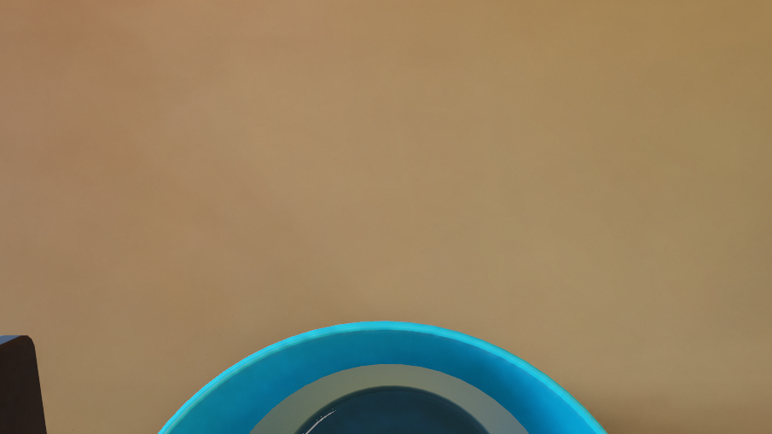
- fingers to the spot at (612, 168) forward along the tool axis: 13.2cm
- tool tip to the spot at (323, 41) along axis: 14.9cm
